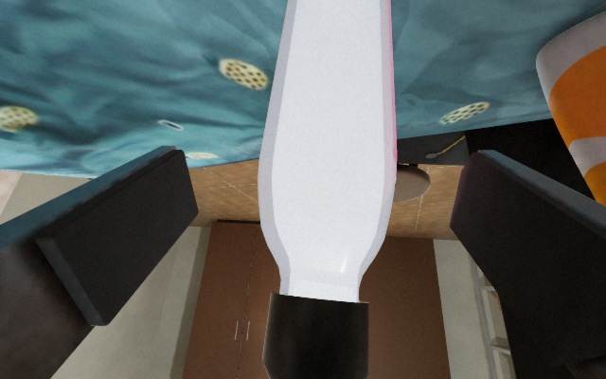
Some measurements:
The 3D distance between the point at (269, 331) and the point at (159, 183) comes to 0.051 metres.
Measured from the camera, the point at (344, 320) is 0.067 metres away.
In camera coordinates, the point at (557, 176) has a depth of 0.269 metres.
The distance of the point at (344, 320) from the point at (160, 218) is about 0.055 metres.
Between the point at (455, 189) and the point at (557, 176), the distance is 1.422 metres.
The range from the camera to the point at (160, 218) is 0.065 metres.
